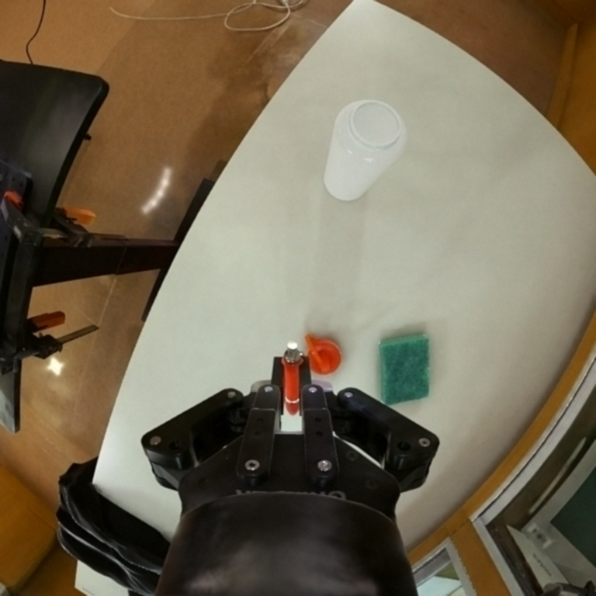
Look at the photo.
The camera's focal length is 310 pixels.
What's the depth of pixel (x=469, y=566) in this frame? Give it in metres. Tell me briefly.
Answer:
The camera is separated from pixel (x=469, y=566) by 0.234 m.
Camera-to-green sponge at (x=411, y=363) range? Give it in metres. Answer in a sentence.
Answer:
The camera's distance to the green sponge at (x=411, y=363) comes out to 0.347 m.
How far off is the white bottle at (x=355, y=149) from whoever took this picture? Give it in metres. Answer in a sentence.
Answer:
In this image, the depth of the white bottle at (x=355, y=149) is roughly 0.186 m.
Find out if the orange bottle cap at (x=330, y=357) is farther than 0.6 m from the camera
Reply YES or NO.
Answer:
NO.
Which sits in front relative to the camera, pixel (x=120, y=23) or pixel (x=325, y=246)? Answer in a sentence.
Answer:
Of pixel (x=120, y=23) and pixel (x=325, y=246), the one in front from the camera's view is pixel (x=325, y=246).
